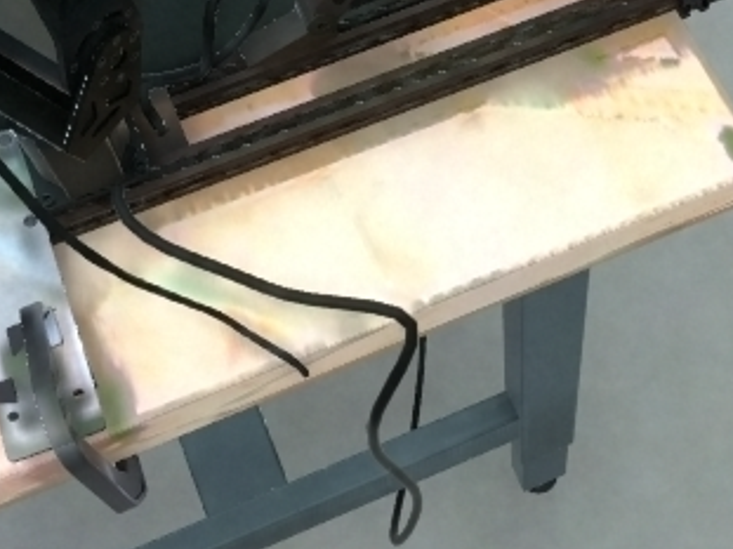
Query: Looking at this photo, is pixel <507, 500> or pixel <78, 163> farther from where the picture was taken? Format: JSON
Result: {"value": "pixel <507, 500>"}
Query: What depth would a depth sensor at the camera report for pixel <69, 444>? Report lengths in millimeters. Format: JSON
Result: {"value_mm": 780}
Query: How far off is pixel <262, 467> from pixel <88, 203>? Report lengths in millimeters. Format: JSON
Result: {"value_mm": 606}
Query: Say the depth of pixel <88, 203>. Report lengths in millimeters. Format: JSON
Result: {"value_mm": 863}
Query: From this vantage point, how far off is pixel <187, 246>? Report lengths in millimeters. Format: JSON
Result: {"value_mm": 868}
